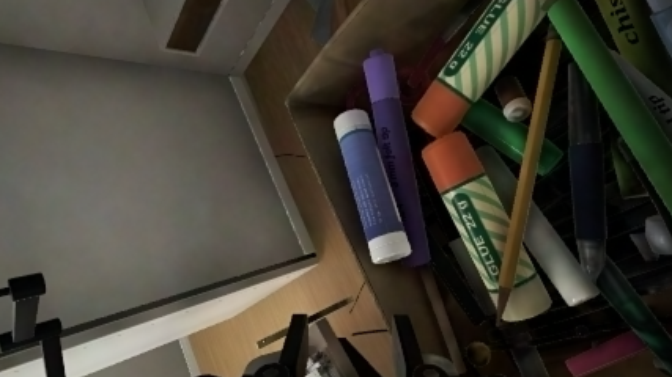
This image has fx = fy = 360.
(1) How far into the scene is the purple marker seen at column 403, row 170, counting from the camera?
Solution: roughly 20.8 centimetres
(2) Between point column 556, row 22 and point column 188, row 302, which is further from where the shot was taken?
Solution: point column 188, row 302
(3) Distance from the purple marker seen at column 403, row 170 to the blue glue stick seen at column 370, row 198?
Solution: roughly 2.7 centimetres
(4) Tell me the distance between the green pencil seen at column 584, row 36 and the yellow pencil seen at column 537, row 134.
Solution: roughly 4.4 centimetres
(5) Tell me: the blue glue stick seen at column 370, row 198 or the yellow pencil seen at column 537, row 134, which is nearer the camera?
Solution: the yellow pencil
